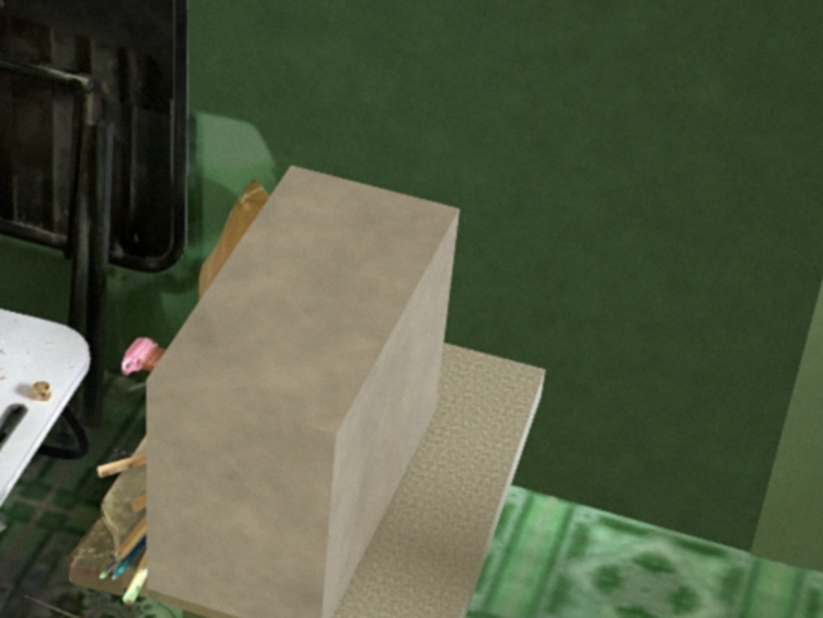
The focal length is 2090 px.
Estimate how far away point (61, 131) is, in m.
2.738
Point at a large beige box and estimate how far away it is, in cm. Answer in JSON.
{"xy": [282, 433], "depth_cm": 205.0}
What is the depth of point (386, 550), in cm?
233.0
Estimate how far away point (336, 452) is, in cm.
205.1
